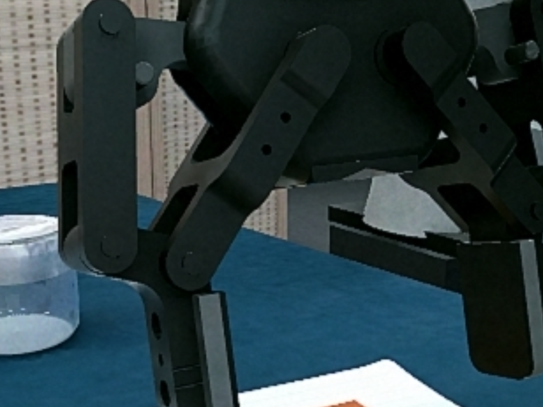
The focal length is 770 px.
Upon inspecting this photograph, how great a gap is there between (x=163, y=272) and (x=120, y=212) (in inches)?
0.67

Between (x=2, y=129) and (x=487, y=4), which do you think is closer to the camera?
(x=487, y=4)

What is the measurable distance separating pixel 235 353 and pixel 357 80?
0.248 m

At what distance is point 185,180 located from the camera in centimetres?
18.9

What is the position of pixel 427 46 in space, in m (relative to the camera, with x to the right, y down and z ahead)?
(0.037, -0.037, 0.195)

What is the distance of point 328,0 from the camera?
0.192 meters

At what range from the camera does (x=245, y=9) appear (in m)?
0.181

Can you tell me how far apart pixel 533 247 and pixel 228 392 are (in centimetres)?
9.6

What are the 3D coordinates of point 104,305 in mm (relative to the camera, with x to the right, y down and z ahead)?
(-107, 66, 487)

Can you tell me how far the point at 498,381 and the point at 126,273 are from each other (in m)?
0.269

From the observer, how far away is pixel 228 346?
0.174 m

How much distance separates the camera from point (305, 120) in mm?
180

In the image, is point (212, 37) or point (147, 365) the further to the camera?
point (147, 365)

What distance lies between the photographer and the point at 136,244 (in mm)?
164

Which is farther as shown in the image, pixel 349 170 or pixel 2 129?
pixel 2 129

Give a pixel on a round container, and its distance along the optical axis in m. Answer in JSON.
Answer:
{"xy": [46, 293], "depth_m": 0.403}

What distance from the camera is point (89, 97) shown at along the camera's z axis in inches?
6.34

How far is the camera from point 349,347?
0.425 metres
